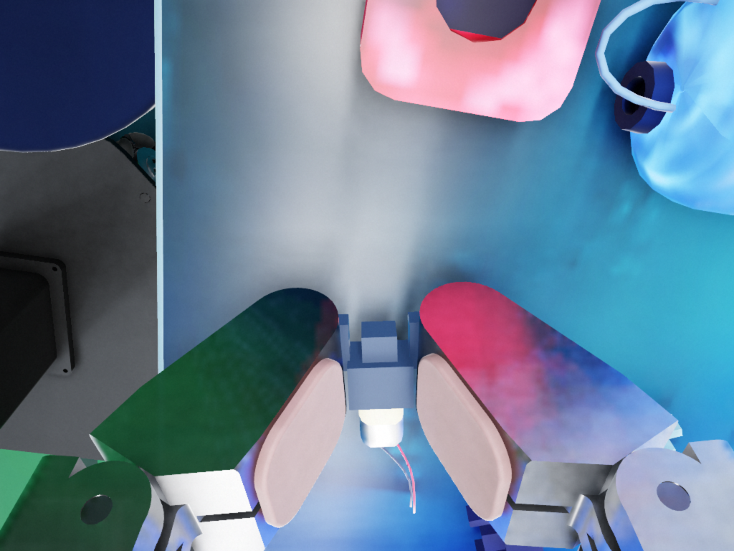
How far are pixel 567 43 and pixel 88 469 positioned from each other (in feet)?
0.373

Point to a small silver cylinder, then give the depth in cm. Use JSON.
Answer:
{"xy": [382, 423], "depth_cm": 14.9}

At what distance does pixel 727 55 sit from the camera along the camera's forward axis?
9.9 cm

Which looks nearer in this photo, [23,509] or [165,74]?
[23,509]

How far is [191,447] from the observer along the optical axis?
0.102 m

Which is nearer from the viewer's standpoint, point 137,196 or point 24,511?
point 24,511

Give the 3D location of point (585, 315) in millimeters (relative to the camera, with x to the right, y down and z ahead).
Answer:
(63, 11, 164)

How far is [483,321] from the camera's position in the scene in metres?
0.122

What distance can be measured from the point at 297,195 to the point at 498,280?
0.060 m

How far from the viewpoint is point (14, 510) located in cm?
9.3

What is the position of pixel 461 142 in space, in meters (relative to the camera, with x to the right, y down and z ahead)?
(0.023, -0.033, 0.140)

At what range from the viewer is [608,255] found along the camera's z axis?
15.5cm

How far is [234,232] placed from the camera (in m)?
0.151

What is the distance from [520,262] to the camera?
15.6 centimetres

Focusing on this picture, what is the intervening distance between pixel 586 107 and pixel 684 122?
0.032 metres

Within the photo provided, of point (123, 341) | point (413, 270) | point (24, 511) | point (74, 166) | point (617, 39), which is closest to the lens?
point (24, 511)

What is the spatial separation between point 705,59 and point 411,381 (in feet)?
0.300

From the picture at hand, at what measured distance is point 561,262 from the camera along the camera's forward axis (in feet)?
0.512
